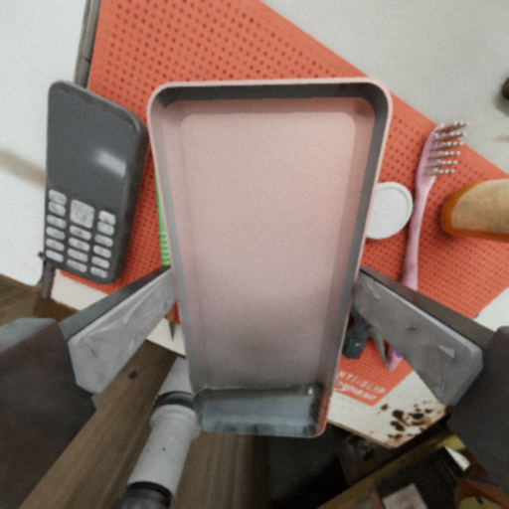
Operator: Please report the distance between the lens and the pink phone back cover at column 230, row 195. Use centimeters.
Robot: 6.0 cm.
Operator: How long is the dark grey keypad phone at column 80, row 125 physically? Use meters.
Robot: 0.108 m.
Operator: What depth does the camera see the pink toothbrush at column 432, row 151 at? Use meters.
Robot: 0.089 m.
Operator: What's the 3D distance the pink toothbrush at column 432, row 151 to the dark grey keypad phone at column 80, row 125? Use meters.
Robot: 0.190 m.
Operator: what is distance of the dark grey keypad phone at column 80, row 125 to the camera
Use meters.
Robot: 0.083 m.
